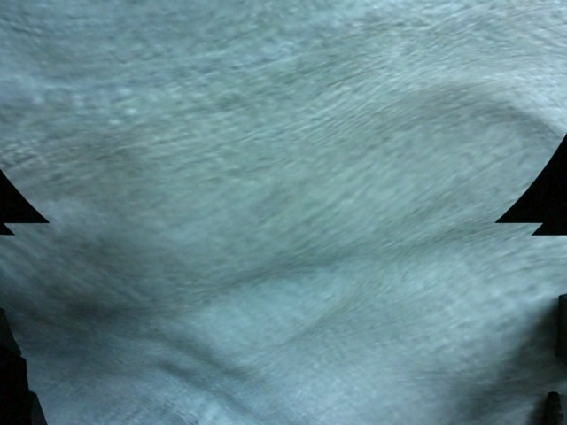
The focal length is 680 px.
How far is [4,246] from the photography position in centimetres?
8.8

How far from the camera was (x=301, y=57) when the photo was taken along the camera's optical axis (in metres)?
0.075

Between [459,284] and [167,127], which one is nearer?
[167,127]

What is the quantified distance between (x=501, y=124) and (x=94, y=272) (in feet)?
0.185

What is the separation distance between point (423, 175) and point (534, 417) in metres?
0.048

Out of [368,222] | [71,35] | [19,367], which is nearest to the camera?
[19,367]

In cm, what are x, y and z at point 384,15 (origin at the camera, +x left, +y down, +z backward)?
(-1.1, -2.2, -7.5)

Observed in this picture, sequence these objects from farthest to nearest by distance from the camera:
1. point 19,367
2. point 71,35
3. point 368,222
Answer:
point 368,222 > point 71,35 > point 19,367

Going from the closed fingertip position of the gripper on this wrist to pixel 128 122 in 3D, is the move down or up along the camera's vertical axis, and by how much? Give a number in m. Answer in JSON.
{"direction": "up", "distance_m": 0.025}

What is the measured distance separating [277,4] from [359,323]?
2.09 inches

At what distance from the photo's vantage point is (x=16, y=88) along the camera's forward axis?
7.6cm

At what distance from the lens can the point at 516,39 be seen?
87 mm

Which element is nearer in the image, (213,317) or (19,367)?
(19,367)

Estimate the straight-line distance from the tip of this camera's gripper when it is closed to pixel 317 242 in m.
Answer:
0.026

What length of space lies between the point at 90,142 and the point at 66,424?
0.058m

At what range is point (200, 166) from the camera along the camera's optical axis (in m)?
0.080

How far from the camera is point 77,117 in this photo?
0.251ft

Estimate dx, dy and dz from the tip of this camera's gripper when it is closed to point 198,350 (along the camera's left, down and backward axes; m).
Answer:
(0.014, 0.006, 0.014)

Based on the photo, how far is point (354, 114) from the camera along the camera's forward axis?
0.080 metres

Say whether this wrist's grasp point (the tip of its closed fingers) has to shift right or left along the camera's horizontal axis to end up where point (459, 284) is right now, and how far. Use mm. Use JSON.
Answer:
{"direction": "right", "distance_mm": 26}

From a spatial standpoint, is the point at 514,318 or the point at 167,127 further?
the point at 514,318

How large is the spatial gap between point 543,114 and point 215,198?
0.043 m

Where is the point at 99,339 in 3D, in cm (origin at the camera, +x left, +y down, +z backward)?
(2.7, 1.9, -9.9)

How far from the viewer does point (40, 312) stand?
0.094 meters

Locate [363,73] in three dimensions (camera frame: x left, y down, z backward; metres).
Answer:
(-0.009, -0.016, -0.077)

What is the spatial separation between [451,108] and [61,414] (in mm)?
79

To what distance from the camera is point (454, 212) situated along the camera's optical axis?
96mm
